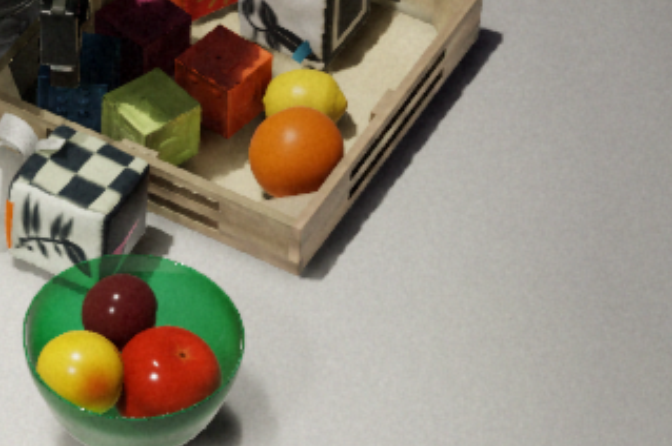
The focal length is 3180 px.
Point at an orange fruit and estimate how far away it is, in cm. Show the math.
Location: (302, 150)
Edge pixels: (253, 173), (338, 131)
Apparent size = √((338 - 253)² + (173 - 131)²) = 95 px
Physical size ≈ 7.1 cm
Distance = focal length · physical size / apparent size = 3180 · 7.1 / 95 = 237.7 cm
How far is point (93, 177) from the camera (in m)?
2.29
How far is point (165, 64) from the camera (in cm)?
245.9
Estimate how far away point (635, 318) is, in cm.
230.6
